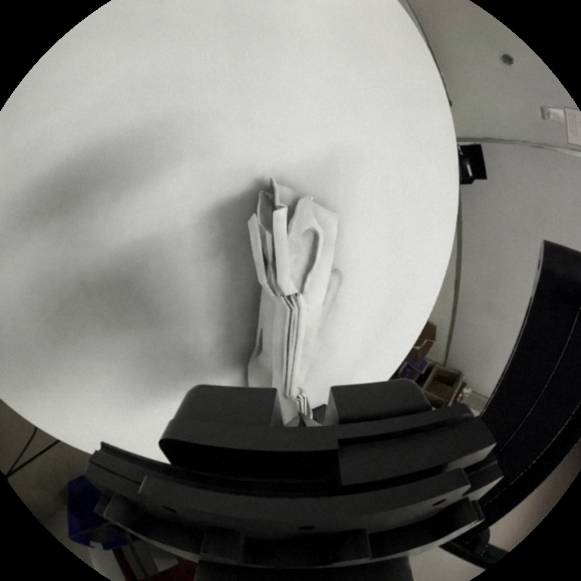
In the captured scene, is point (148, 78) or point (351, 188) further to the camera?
point (351, 188)

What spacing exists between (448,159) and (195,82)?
549 millimetres

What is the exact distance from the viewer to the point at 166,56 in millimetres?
82

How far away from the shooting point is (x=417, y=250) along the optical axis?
1.153 ft

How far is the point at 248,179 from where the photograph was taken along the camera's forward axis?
15.0 cm

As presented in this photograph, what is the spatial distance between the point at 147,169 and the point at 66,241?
6.4cm

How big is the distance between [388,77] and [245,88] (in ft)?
0.797

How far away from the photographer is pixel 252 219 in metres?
0.103

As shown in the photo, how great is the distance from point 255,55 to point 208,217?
14.0cm

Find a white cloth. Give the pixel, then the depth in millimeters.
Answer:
[288,304], 110 millimeters

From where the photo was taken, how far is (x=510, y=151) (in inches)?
25.55

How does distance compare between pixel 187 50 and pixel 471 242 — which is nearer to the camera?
pixel 187 50

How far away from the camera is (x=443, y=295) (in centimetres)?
159.4

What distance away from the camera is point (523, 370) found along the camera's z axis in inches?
2.63

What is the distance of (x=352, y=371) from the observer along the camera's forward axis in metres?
0.311

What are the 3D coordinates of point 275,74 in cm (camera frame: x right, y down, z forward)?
(-1.2, -17.2, 13.2)

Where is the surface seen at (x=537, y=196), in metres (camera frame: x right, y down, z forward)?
(1.267, -0.483, 0.650)
